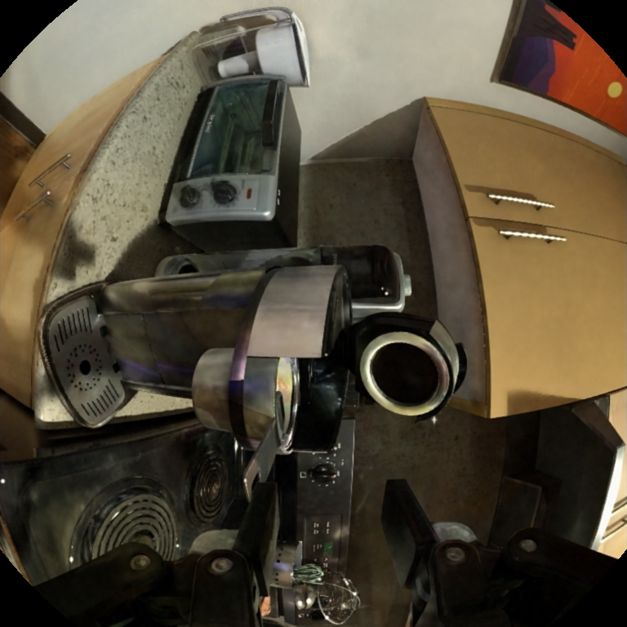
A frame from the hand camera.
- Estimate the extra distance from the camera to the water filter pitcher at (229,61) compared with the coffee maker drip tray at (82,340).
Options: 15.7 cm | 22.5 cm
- 15.7 cm
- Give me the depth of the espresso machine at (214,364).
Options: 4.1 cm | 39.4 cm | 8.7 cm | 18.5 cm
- 18.5 cm
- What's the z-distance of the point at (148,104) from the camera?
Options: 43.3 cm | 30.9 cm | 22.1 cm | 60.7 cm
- 30.9 cm
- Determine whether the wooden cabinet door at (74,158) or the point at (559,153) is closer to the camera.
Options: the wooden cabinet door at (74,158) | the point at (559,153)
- the wooden cabinet door at (74,158)
